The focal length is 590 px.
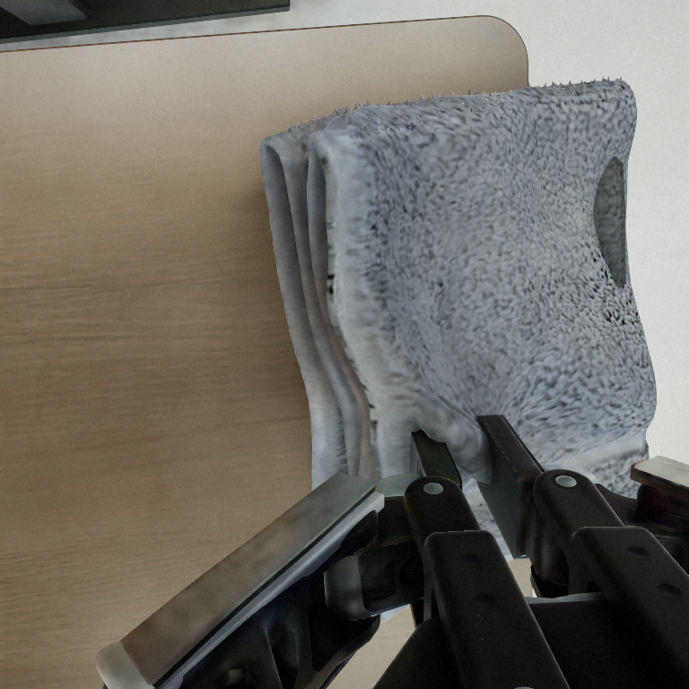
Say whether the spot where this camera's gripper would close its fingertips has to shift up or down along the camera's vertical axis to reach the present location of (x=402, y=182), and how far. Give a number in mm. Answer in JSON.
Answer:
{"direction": "up", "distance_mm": 71}

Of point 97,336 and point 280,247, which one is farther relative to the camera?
point 97,336

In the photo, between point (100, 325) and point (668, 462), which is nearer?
point (668, 462)

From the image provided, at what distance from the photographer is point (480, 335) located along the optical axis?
0.182 m

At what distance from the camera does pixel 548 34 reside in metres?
0.870

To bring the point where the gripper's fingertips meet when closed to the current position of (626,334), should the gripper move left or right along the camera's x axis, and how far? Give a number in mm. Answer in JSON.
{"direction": "right", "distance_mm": 69}

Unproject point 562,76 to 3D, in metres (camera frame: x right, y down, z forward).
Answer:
(0.326, -0.400, 0.887)

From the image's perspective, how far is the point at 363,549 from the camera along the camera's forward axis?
11.3 cm

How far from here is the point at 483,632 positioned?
7.7cm

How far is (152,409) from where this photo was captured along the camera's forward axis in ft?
0.761

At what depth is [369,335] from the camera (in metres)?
0.154

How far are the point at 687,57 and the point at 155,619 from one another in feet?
3.564

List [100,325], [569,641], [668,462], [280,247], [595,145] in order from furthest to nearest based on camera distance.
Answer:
[100,325]
[595,145]
[280,247]
[668,462]
[569,641]

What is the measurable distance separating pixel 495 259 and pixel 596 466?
0.100 m

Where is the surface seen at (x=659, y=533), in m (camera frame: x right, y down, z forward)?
(0.060, 0.036, 0.113)

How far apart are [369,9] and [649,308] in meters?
0.651

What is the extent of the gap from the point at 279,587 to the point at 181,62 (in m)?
0.177

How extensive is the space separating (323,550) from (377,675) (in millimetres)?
213

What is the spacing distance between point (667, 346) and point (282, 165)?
1033mm

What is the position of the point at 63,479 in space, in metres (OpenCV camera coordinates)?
(-0.112, 0.054, 0.236)

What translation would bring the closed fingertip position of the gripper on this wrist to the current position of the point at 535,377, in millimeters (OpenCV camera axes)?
(31, -19, 27)

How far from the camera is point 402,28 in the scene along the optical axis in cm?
20.5

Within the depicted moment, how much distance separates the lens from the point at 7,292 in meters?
0.215

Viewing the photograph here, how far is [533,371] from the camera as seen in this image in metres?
0.194

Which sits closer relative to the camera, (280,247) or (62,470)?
(280,247)

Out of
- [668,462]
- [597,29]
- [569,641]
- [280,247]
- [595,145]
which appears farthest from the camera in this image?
[597,29]

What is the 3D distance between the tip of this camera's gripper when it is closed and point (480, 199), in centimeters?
7.1
